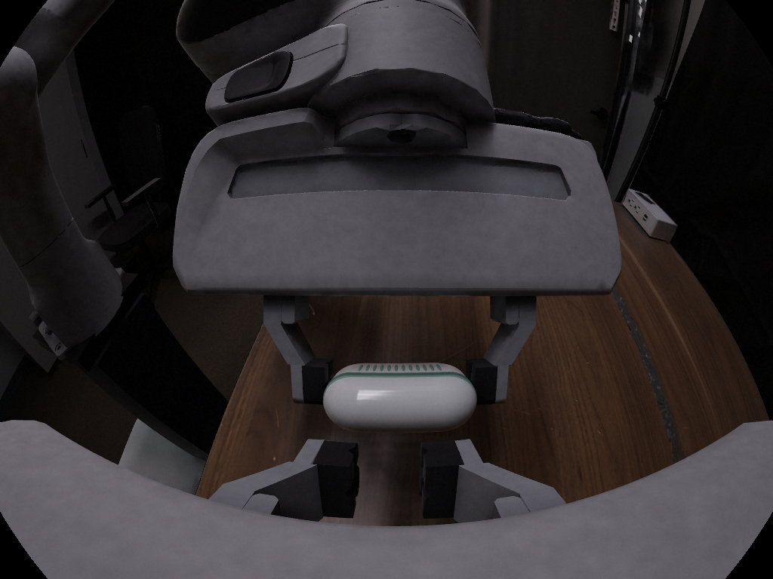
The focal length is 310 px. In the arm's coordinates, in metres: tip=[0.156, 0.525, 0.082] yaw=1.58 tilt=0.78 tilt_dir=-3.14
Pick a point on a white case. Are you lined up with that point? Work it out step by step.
White case: at (358, 397)
Spot straight below the gripper: (390, 507)
Gap right in the picture ~ -0.011 m
Gap up in the picture ~ 0.023 m
Picture right, in the arm's axes = (cos(yaw), sin(yaw)) = (cos(1.58), sin(1.58)) = (-0.009, 1.000)
Picture up, in the arm's axes = (-sin(yaw), cos(yaw)) = (-1.000, -0.009)
Move = gap right * picture right + gap up * picture up = -0.011 * (-0.009, 1.000) + 0.023 * (-1.000, -0.009) = (-0.023, -0.011) m
Goal = tip + move = (0.156, 0.525) + (-0.023, -0.011) = (0.133, 0.514) m
Distance to move = sqrt((-0.023)**2 + (-0.011)**2) = 0.025 m
Lined up (within 0.02 m)? 0.025 >= 0.02, so no
